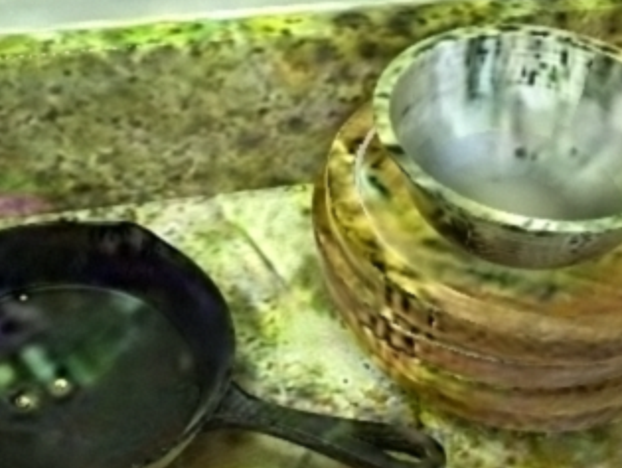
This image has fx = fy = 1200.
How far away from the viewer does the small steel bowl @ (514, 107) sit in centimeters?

~56.5 cm.

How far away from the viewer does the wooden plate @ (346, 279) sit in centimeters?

~53.1 cm.

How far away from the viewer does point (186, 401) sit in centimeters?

~54.4 cm.

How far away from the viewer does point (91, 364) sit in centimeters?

~55.8 cm.

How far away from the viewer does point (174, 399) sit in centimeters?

~54.5 cm.

